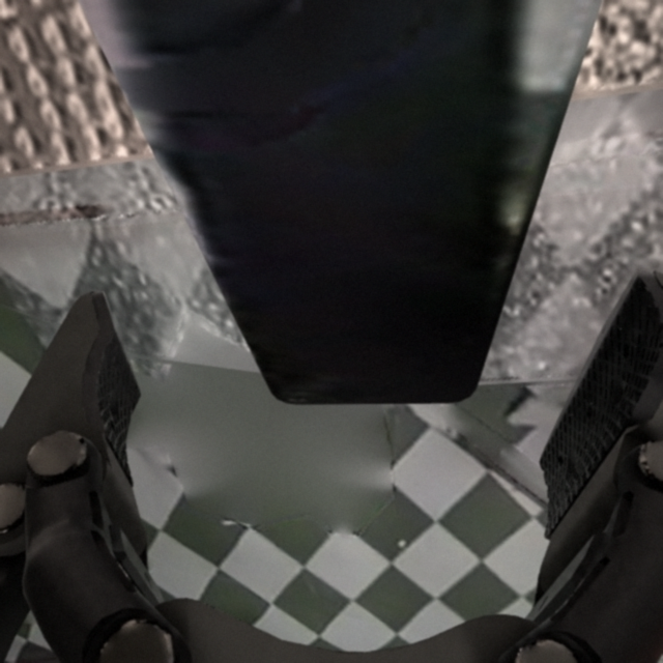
Based on this photo, what's the distance between the point at 552,581 and the point at 125,41? Measure in millimeters.

roughly 122mm

What is the distance between the camera and the point at 337,283? Measure in millimeters.

roughly 143mm

Quick check: how far is the point at 46,409 from the point at 476,13? Measure in millimeters.

roughly 99mm

Taking depth into account, what's the distance between the point at 337,283 and the point at 76,546? Measure in millimeters.

roughly 91mm

Depth reading at the point at 46,409? Measure in millimeters.

roughly 96mm

